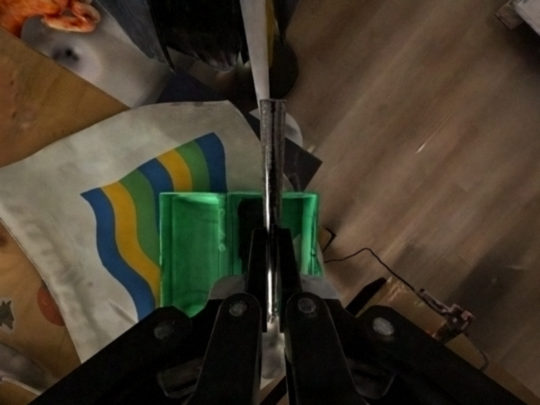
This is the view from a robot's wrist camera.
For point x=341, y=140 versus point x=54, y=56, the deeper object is point x=341, y=140.
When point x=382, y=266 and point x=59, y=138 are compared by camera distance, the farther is point x=382, y=266.
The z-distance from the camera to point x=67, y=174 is 229 mm.
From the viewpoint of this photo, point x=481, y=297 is 1229 mm away.
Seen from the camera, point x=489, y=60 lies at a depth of 1144 mm.
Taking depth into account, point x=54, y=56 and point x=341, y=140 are 1213 mm apart.
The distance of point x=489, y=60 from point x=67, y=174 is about 1806 mm.
